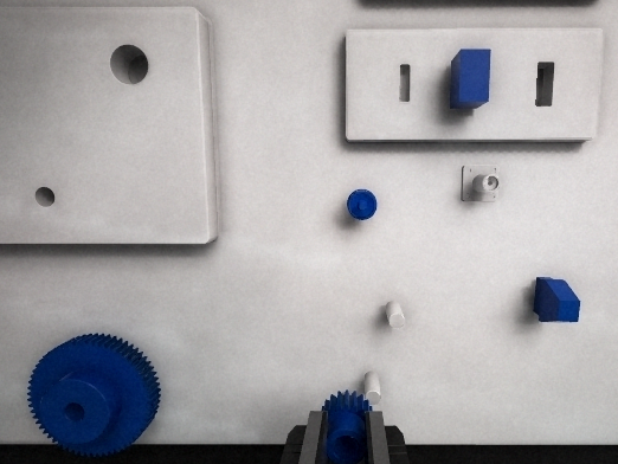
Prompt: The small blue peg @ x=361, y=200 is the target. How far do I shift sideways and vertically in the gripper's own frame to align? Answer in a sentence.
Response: The in-plane displacement from the gripper axis to the small blue peg @ x=361, y=200 amounts to 0.7 centimeters right and 9.0 centimeters up.

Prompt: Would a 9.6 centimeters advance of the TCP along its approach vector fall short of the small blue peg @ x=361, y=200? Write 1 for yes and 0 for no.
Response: 0

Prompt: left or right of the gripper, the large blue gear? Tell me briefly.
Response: Left, no doubt.

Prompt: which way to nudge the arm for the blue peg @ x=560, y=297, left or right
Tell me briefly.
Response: Going by the photo, right.

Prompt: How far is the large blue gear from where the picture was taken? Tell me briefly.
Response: About 18.2 centimeters.

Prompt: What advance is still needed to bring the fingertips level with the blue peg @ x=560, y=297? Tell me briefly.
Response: Estimated 3.4 centimeters.

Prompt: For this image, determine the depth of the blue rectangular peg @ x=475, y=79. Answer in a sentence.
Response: The blue rectangular peg @ x=475, y=79 sits about 16.0 centimeters away.

